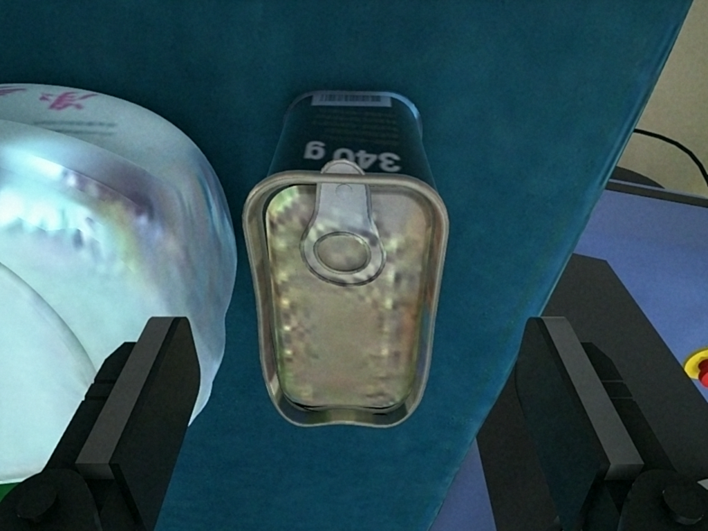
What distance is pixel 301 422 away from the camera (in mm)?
184

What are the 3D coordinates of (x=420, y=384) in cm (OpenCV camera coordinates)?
(2.2, 3.9, 17.3)

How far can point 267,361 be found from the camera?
167 millimetres

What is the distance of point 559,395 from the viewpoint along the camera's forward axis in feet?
0.308

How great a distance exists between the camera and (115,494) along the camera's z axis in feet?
0.265

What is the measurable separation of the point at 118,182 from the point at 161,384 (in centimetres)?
7.3

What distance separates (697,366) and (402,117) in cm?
78.3

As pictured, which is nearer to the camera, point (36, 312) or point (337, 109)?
point (36, 312)

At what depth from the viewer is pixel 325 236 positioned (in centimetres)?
14.2

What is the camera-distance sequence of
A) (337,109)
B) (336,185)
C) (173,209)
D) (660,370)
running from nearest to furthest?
(336,185), (173,209), (337,109), (660,370)

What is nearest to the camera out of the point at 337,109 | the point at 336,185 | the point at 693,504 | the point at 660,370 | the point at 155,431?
the point at 693,504

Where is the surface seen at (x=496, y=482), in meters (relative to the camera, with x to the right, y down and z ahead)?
(0.126, 0.192, 0.460)

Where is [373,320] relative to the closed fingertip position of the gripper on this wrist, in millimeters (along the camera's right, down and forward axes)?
(5, 0, 45)

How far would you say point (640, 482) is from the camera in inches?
2.94

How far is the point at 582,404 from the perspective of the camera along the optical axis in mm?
88

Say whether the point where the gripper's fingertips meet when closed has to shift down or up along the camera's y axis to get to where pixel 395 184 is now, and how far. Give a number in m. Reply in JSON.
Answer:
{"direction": "up", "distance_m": 0.038}

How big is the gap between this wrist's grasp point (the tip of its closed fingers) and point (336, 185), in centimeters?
4.2

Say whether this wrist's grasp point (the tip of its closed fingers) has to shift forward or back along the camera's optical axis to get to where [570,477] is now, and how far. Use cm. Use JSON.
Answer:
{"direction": "back", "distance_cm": 2.7}

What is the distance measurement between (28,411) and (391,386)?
114mm

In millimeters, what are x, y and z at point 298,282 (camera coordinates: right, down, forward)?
(-16, 5, 154)

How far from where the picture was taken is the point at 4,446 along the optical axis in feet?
0.547

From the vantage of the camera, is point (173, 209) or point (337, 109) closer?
point (173, 209)

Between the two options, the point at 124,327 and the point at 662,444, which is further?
the point at 662,444

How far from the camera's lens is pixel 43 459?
0.172 meters

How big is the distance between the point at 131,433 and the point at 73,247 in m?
0.070

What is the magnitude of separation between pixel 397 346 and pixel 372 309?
1.8cm

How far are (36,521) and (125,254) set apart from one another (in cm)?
8.2
